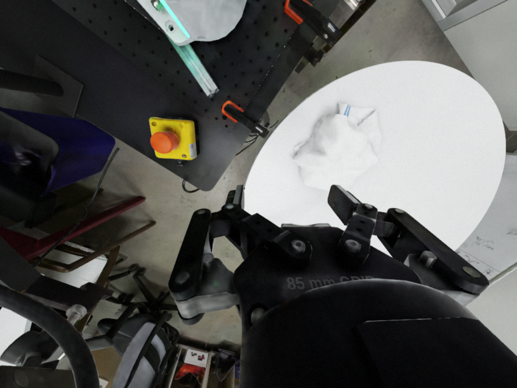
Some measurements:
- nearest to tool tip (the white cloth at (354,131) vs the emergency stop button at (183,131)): emergency stop button
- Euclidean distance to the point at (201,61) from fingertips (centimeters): 31
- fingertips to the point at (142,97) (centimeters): 37
